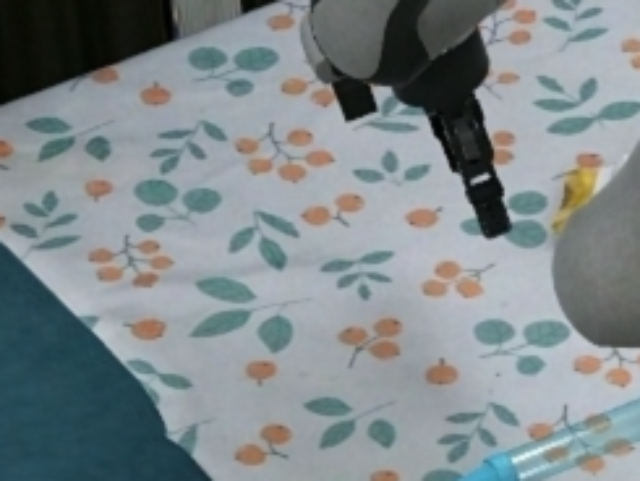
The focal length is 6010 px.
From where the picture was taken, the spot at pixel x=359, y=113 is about 4.34 metres away.
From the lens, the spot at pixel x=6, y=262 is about 4.63 metres away.
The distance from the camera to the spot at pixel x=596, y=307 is 3.96 metres.
